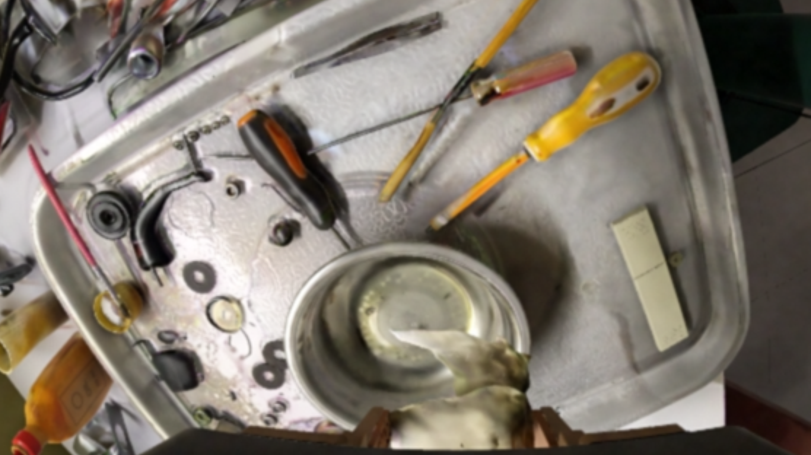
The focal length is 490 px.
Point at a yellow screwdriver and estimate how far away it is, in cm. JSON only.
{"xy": [619, 88], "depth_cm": 24.5}
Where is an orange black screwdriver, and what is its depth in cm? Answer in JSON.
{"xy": [314, 201], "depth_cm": 26.5}
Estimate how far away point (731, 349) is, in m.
0.315
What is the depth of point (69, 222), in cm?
24.0
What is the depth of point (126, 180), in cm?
26.4
